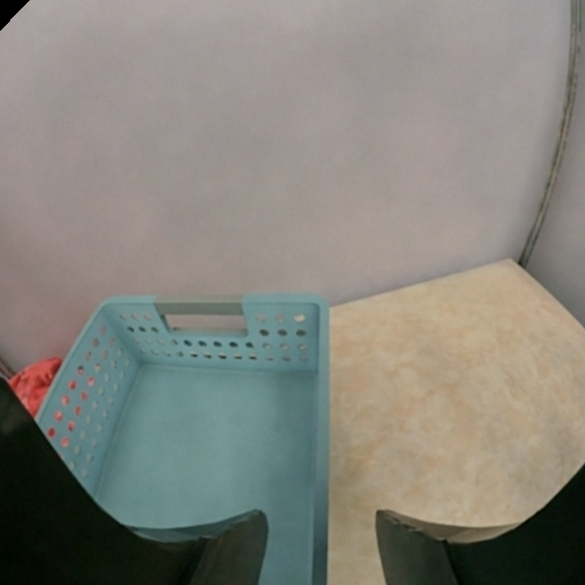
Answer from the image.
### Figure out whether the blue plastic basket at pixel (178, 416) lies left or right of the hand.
Left, I think.

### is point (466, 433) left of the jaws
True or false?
false

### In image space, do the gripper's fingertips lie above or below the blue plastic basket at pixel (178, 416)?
In the image, the gripper's fingertips are below the blue plastic basket at pixel (178, 416).

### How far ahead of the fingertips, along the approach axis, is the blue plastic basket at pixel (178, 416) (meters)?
0.125 meters in the pointing direction.

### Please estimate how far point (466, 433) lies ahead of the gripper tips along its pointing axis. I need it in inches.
Point (466, 433): 8.1 inches.

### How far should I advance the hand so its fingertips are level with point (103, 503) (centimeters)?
4.5 centimeters more.

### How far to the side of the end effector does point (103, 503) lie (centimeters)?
My estimate is 18.0 centimeters to the left.

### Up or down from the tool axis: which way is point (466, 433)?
To aim directly at point (466, 433), the end effector must shift, in its own frame, down.

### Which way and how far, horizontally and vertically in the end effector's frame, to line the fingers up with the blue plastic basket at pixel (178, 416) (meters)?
It's 0.124 meters to the left and 0.040 meters down.

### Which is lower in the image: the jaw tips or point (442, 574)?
Point (442, 574) is lower in the image.

